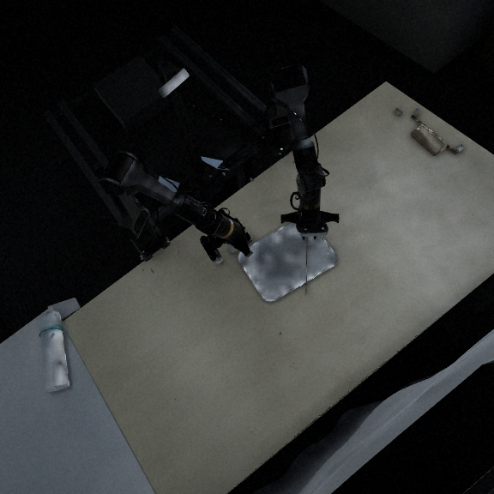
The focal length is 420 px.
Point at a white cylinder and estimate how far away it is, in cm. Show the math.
Position in the image: (50, 328)
Opposite edges: (48, 311), (58, 390)
Size in the image = √((58 - 48)² + (390 - 311)²) = 80 px
True size ≈ 24.2 cm
Distance = focal length × true size / size in the image = 420 × 24.2 / 80 = 127.0 cm
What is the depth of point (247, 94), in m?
1.61
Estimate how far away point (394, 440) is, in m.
1.71
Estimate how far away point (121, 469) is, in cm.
115.6
